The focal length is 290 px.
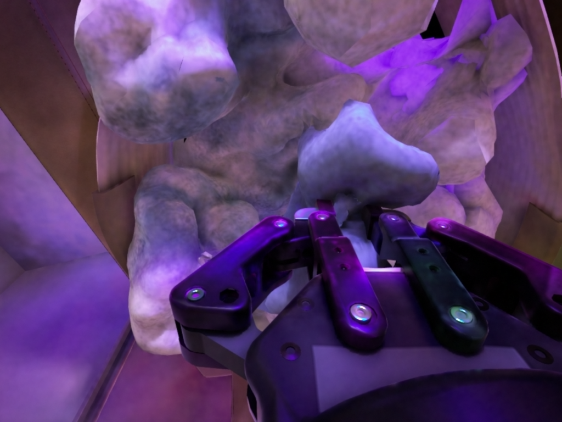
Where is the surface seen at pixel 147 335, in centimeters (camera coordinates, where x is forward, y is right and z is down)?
(25.9, -11.8, 11.0)

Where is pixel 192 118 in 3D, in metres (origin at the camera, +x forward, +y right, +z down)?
(0.181, -0.055, -0.057)

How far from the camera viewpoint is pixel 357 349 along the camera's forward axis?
0.237ft

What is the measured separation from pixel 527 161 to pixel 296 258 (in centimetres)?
25.2

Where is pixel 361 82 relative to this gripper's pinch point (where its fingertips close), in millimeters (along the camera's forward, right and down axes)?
(48, 27, -89)

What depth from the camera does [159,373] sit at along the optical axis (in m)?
0.693

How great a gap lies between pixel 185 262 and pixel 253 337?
17.1cm

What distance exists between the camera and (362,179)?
0.131 meters

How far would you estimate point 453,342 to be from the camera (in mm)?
71

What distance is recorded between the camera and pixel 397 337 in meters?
0.075

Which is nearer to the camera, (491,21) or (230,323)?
(230,323)

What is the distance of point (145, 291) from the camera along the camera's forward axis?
0.777 ft

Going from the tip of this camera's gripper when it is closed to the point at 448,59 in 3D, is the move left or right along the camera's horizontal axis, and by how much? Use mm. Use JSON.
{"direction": "right", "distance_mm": 94}

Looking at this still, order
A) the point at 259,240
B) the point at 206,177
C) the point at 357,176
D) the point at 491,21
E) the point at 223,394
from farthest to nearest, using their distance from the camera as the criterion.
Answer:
the point at 223,394, the point at 206,177, the point at 491,21, the point at 357,176, the point at 259,240

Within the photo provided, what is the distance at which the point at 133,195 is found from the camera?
266 millimetres

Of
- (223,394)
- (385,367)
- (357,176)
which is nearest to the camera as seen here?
(385,367)

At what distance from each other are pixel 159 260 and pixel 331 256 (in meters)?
0.182

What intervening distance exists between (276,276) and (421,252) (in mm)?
58

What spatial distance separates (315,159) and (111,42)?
0.125m

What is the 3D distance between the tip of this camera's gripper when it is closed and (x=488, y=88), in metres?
0.134

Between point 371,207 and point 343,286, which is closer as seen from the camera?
point 343,286

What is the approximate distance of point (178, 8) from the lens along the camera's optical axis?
0.514 ft

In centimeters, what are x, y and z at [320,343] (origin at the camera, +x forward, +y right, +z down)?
(7.4, 1.0, 3.3)

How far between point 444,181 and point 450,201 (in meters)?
0.036

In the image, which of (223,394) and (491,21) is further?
(223,394)

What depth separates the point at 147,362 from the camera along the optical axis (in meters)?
0.727

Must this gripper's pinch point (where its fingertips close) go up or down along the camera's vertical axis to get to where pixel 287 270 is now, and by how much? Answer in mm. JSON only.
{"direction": "down", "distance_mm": 33}
